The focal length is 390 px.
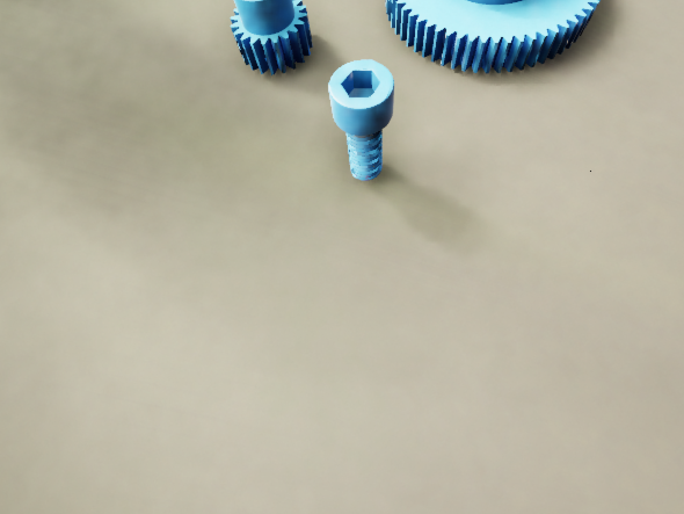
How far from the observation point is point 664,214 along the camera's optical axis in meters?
0.090

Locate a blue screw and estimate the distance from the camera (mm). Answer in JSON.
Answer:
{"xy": [354, 89], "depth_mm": 82}

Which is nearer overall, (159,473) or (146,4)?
(159,473)

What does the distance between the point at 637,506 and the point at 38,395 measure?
0.123m

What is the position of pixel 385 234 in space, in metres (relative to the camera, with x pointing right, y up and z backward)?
(0.011, 0.005, -0.094)

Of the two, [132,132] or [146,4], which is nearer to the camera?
[132,132]

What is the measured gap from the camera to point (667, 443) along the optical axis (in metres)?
0.073

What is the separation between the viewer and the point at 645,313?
0.082 m

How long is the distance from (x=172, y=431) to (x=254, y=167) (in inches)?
2.60

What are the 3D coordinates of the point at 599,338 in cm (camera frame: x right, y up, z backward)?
(5.4, -1.7, -8.1)

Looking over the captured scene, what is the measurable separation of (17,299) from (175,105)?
0.219 feet

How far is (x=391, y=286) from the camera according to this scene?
8.9 cm

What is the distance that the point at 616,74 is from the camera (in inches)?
4.18

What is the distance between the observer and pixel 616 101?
0.338 feet

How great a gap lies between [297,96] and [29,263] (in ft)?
0.275

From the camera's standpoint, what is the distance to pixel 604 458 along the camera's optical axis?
0.073 metres

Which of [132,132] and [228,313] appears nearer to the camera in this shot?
[228,313]

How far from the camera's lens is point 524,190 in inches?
3.76
